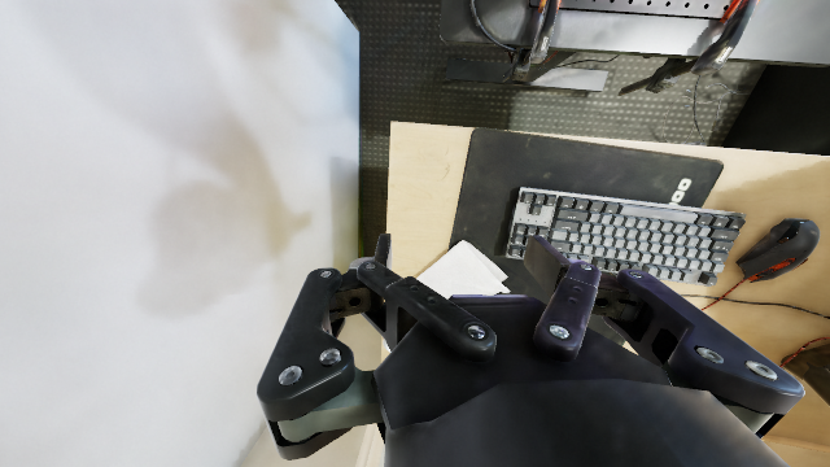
In the gripper's frame, what is the left/right and up/down move toward the black desk mat seen at 540,161? Right by 19.5 cm, then up by 0.9 cm.
In the gripper's frame, what is the left/right and up/down move toward the surface at 536,42? Right by 16.3 cm, then up by 18.3 cm.
In the gripper's frame, what is the left/right and up/down move toward the surface at 422,139? Left by 0.9 cm, then up by 4.3 cm.
